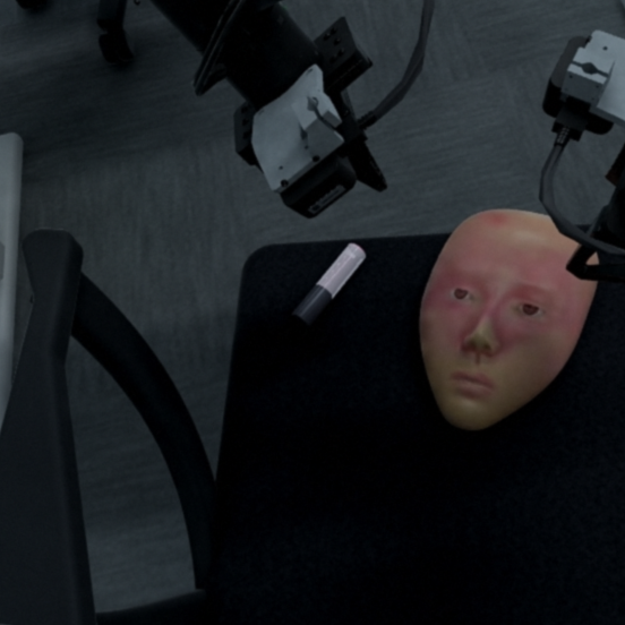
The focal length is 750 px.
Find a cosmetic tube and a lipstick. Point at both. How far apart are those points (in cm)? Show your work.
Cosmetic tube: pixel (350, 264), depth ~ 68.3 cm
Lipstick: pixel (310, 301), depth ~ 66.7 cm
Offset across the image ~ 4.9 cm
Depth offset = 68.3 - 66.7 = 1.6 cm
Total distance = sqrt(offset across the image**2 + depth offset**2) = sqrt(4.9**2 + 1.6**2) = 5.2 cm
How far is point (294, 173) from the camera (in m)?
0.43
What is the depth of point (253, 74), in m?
0.46
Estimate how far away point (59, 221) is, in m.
1.43
